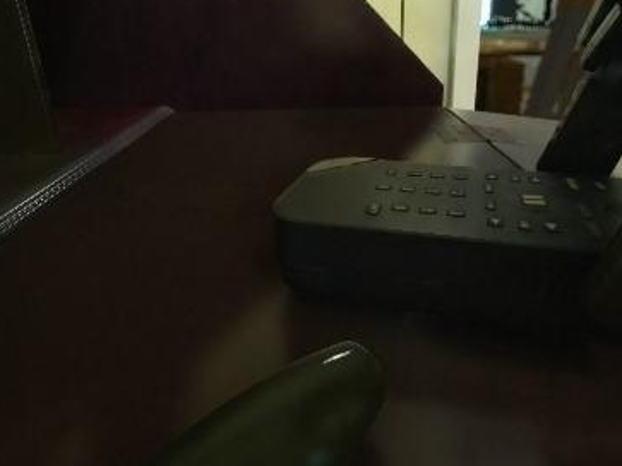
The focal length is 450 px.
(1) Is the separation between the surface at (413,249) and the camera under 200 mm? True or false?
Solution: true
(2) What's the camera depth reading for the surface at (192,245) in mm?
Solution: The surface at (192,245) lies at roughly 169 mm from the camera.
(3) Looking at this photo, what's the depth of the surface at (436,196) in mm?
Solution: The estimated depth of the surface at (436,196) from the camera is 128 mm.
